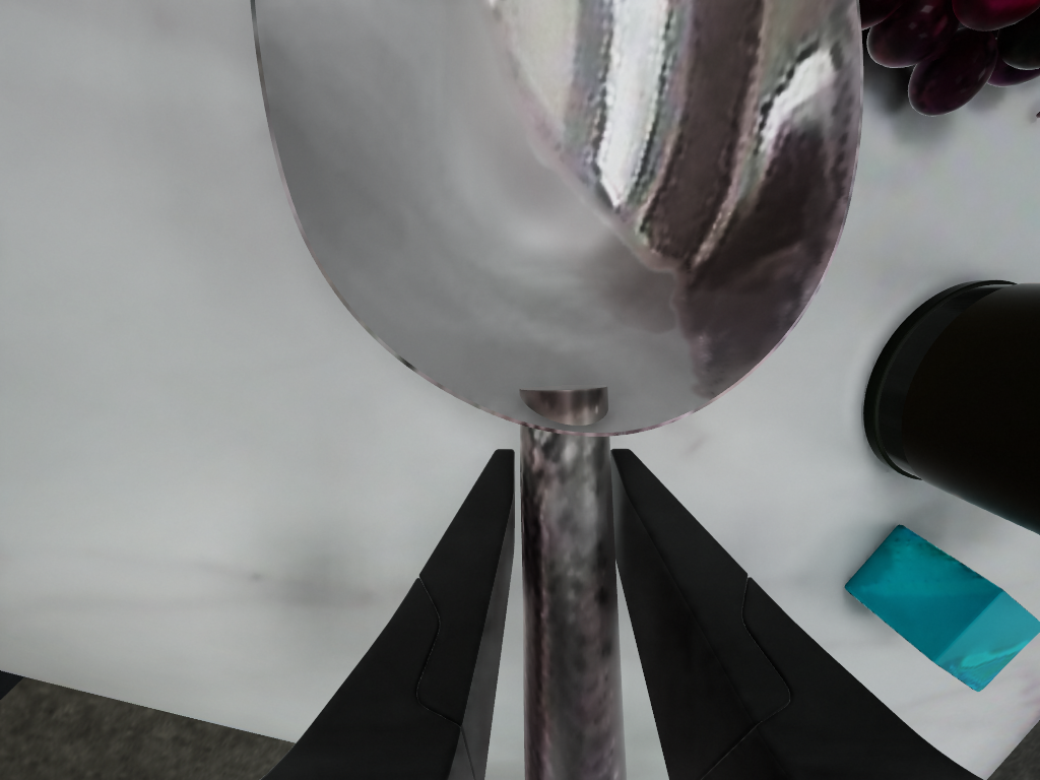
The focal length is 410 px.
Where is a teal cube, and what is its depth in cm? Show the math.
Pixel: (902, 593)
Edge pixels: (912, 645), (973, 570)
Span in pixels = sqrt((973 - 912)^2 + (645 - 570)^2) = 97 px
Physical span: about 3.8 cm
Depth = focal length * physical span / span in pixels = 410 * 3.8 / 97 = 16.1 cm
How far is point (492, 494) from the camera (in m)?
0.074
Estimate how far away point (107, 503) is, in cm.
12.6
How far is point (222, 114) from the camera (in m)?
0.106
